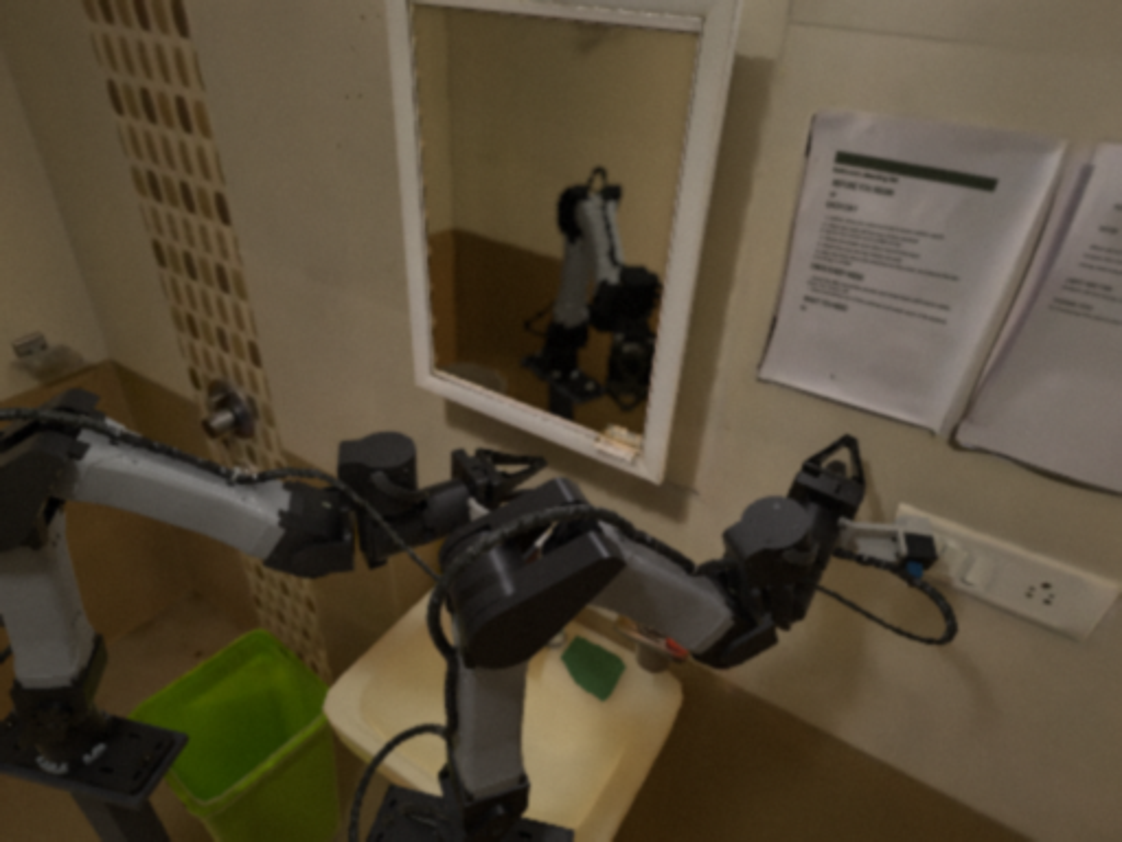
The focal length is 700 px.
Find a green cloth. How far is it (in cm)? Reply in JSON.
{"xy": [608, 665], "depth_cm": 115.7}
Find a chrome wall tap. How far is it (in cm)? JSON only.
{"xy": [242, 426], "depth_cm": 155.5}
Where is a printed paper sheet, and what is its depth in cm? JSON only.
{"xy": [903, 288], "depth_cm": 68.9}
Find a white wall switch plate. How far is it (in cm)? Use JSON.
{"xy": [1061, 599], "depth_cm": 74.1}
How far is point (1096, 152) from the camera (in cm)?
56.3
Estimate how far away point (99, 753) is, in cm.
77.3
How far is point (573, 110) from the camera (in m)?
0.68
